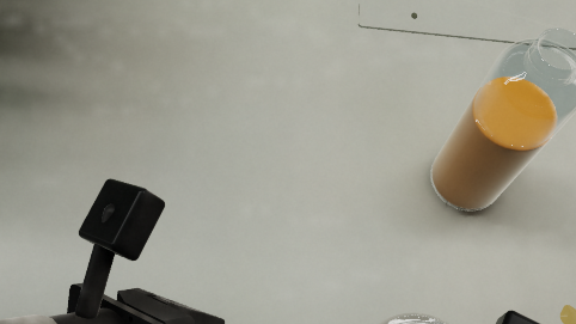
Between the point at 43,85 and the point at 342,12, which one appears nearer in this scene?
the point at 43,85

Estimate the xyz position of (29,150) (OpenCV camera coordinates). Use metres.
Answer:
(-0.248, -0.011, 0.622)

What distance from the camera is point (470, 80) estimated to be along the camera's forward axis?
0.688 metres

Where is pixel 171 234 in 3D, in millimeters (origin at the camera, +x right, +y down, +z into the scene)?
(-106, 66, 595)

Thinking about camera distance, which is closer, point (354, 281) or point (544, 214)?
point (354, 281)

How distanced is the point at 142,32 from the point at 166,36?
0.084 ft

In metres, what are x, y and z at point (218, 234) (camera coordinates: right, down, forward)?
(-0.064, 0.066, 0.598)

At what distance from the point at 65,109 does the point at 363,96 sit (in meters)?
0.298

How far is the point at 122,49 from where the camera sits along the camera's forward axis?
0.678 m

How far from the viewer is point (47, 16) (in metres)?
0.690

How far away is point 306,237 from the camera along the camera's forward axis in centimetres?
60.3

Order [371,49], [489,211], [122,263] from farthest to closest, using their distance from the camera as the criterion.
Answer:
1. [371,49]
2. [489,211]
3. [122,263]

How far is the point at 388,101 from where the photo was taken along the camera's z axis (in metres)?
0.671

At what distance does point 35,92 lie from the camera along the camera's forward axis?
64.9 centimetres

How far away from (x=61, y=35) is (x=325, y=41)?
0.277 m

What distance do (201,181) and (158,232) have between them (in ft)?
0.208

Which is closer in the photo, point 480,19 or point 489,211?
point 489,211

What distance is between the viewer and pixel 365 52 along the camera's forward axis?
695mm

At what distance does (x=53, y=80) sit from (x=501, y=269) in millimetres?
466

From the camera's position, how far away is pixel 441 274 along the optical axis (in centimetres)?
59.7

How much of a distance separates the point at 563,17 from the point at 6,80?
58.9cm

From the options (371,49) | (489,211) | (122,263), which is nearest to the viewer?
(122,263)

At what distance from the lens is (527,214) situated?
627 mm
